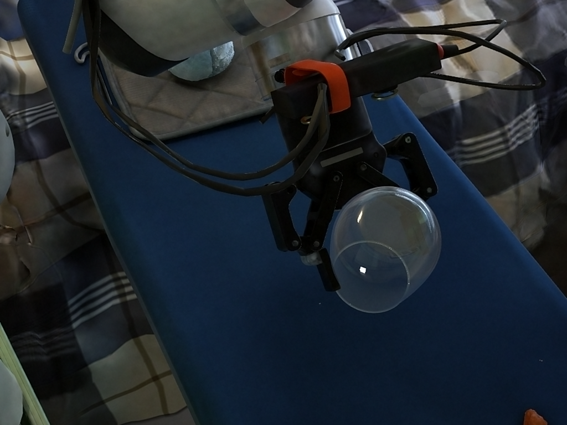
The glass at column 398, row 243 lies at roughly 0.91 m from the camera.
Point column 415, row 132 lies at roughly 1.21 m from the camera.
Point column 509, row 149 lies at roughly 1.66 m from the camera.
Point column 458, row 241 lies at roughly 1.10 m from the camera.
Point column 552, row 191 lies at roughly 1.76 m from the camera.
